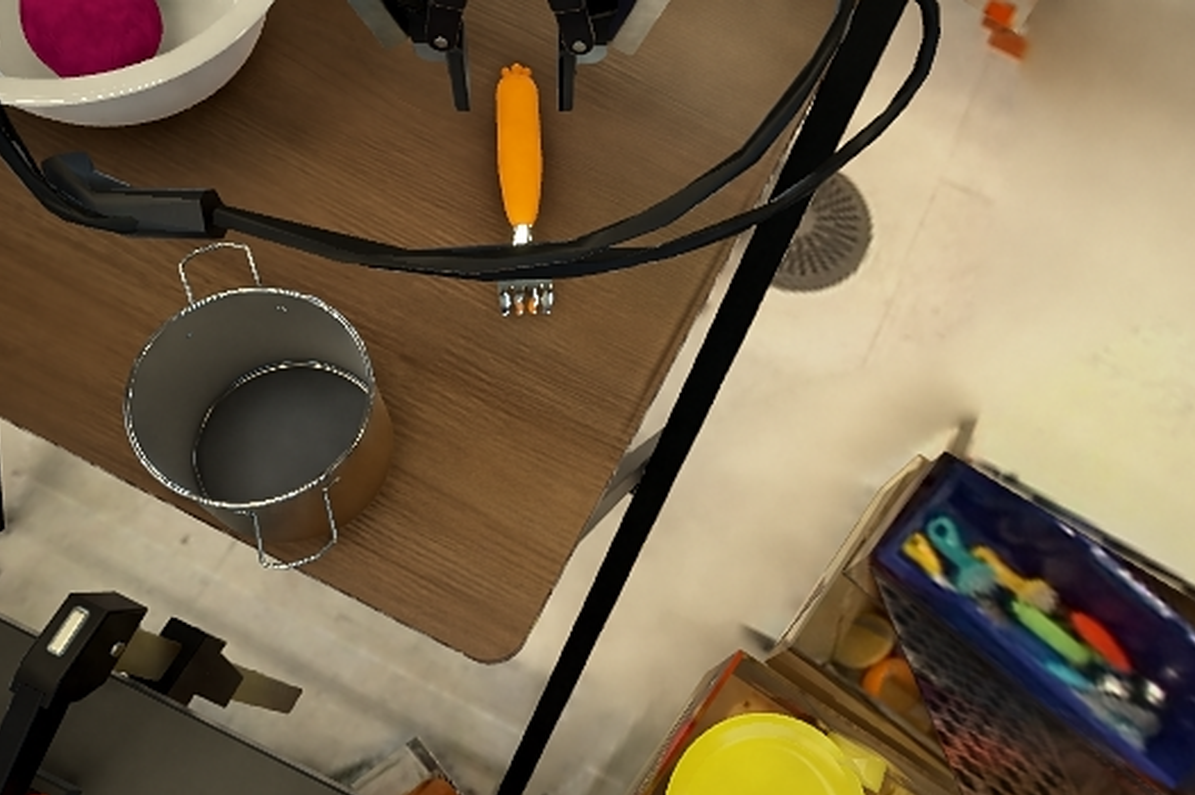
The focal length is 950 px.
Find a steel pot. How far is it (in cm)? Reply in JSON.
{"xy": [303, 462], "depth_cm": 42.7}
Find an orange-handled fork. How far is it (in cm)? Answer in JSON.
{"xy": [514, 130], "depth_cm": 47.5}
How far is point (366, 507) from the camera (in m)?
0.422
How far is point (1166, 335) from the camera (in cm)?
130.7
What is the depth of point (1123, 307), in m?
1.314
